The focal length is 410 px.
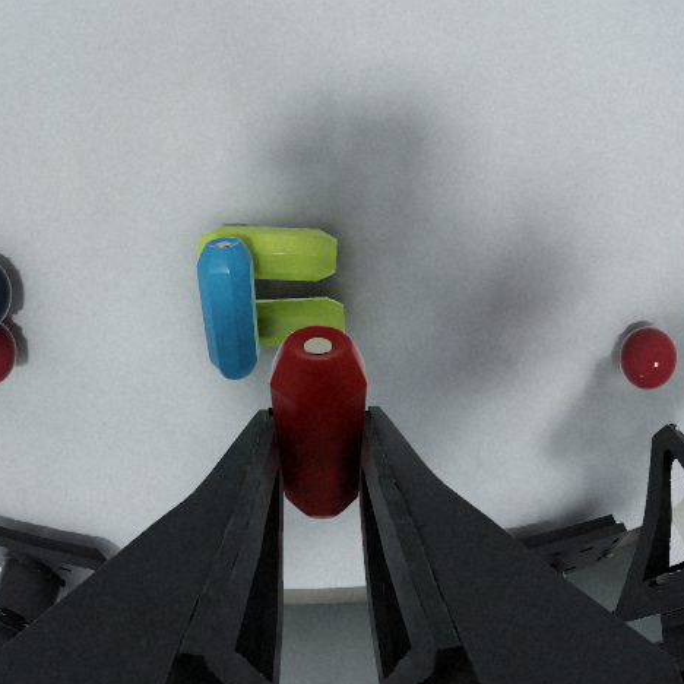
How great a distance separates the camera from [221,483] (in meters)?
0.061

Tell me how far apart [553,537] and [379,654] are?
0.967 ft

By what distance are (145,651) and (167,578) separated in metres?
0.011

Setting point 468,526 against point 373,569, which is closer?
point 468,526

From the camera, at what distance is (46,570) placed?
262 millimetres

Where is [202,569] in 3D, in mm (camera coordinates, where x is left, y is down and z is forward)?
(17, 27, 41)

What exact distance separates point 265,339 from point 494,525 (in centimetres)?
12.7

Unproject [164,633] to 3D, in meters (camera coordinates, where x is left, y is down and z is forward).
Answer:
(0.018, 0.030, 0.031)

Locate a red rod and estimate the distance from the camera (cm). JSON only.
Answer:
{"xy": [309, 442], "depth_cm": 7.7}

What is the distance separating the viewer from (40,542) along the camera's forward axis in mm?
272

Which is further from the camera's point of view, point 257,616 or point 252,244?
point 252,244

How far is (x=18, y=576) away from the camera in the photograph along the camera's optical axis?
0.787 ft

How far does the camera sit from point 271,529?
0.263 ft

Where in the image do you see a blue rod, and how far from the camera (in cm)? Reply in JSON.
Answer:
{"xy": [230, 263], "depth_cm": 12.5}

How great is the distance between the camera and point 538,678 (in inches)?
0.99

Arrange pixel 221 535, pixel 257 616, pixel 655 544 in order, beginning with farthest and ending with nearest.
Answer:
pixel 655 544 > pixel 257 616 > pixel 221 535

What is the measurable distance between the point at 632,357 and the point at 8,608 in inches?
19.59

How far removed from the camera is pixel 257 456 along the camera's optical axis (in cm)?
7.0

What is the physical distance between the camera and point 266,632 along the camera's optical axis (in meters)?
0.067
